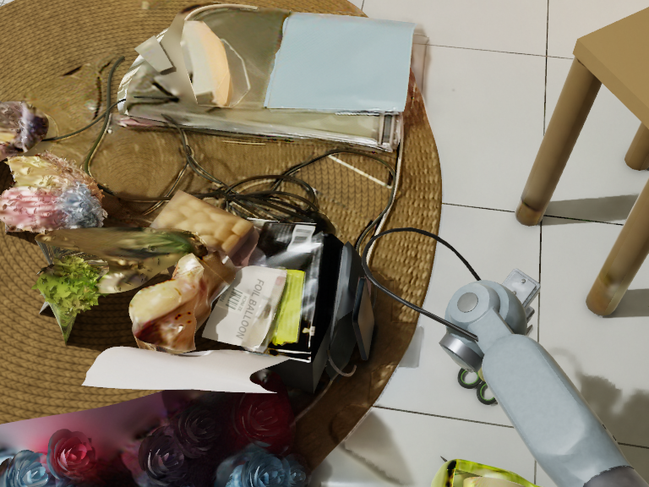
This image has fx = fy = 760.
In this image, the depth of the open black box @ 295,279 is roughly 1.24 m.
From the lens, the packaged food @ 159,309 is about 1.12 m away.
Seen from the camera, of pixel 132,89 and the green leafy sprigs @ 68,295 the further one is pixel 132,89.
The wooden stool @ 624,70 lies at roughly 1.07 m from the camera.
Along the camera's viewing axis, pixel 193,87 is 1.57 m out.
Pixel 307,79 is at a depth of 1.62 m.
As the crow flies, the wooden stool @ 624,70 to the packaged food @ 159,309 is 0.75 m.
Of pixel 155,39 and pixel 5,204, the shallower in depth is pixel 5,204.
